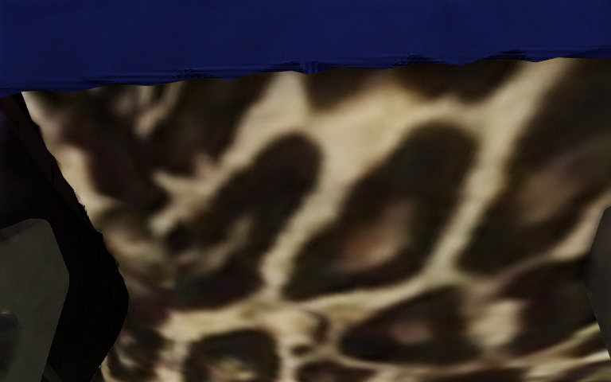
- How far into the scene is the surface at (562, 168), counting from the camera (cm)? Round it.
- Looks like 7 centimeters.
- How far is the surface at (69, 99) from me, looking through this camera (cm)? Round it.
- The depth is 8 centimeters.
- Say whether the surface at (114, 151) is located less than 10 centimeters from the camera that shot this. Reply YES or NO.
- YES.
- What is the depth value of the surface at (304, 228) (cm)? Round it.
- Roughly 8 centimeters.
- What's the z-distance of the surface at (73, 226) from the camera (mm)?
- Close to 106 millimeters.
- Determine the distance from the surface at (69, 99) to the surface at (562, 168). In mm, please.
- Around 78 millimeters.
